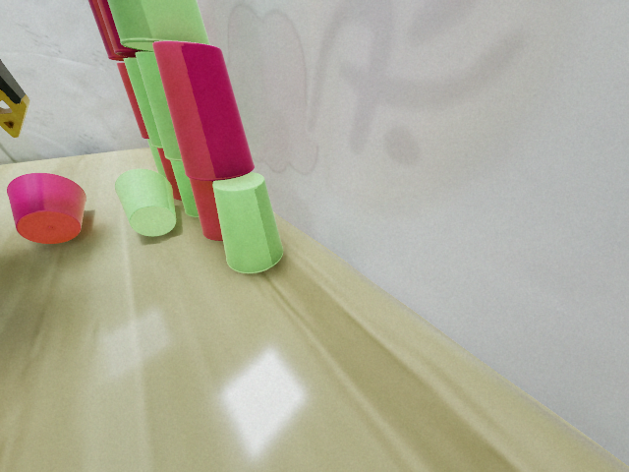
Q1. Give me the depth of the green cup at (154, 193). [cm] Answer in JSON.
A1. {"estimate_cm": 23.1}

Q2. I want to know how far the pink cup at (214, 132) is from the camera. [cm] Answer in JSON.
A2. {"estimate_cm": 14.4}

Q3. how far is the point at (172, 147) from the pink cup at (214, 132) in real life
[cm] Answer in JSON.
A3. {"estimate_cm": 8.3}

